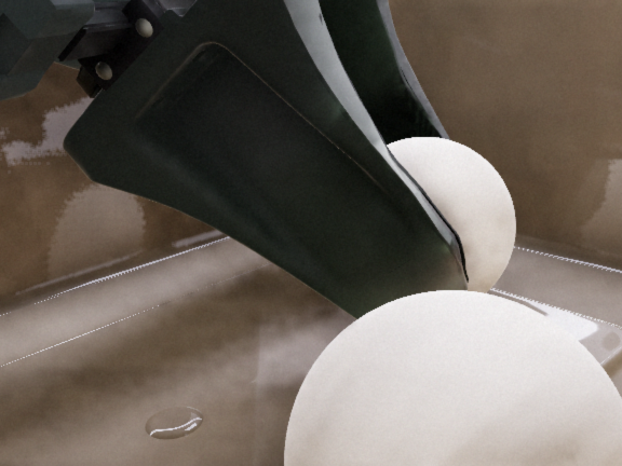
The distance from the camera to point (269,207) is 13 centimeters.
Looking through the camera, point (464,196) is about 14 centimeters away.
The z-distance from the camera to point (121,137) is 12 centimeters.
